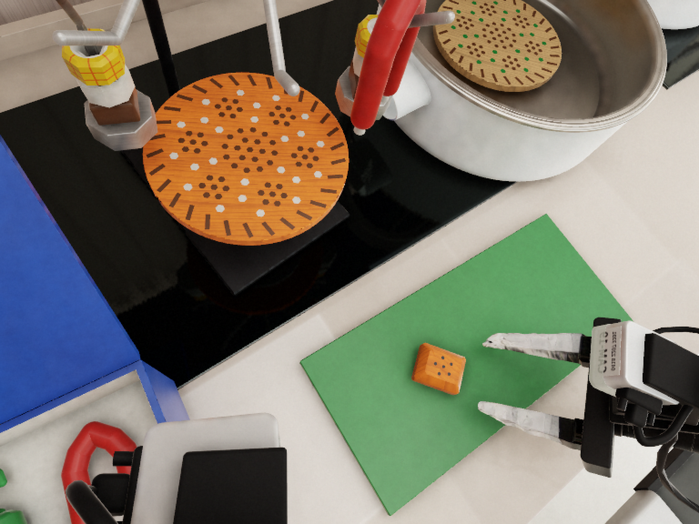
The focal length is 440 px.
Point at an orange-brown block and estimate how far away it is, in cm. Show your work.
Location: (433, 367)
Endpoints: (415, 360), (462, 377)
Span in pixels = √((462 - 415)² + (377 - 360)²) = 50 px
True span ≈ 4.4 cm
Distance from the camera = focal length · true span / span in pixels = 440 · 4.4 / 50 = 38.7 cm
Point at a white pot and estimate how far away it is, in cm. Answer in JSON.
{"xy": [456, 125], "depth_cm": 45.8}
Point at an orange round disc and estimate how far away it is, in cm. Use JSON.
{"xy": [213, 168], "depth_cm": 35.2}
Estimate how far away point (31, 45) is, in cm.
48.5
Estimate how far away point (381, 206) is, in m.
0.488
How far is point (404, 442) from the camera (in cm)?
39.4
